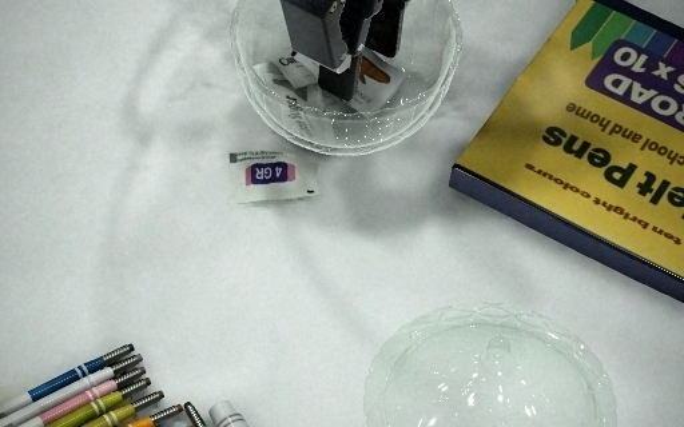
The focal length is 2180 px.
(1) Distance of the sweetener packet at (291, 64) from the lens?
Solution: Approx. 118.3 centimeters
(2) I need to know if the spot at pixel (257, 219) is closer than 200 centimeters to the camera.
Solution: Yes
(3) What distance is the sugar packet at (294, 183) from the camera at?
Solution: Approx. 115.0 centimeters
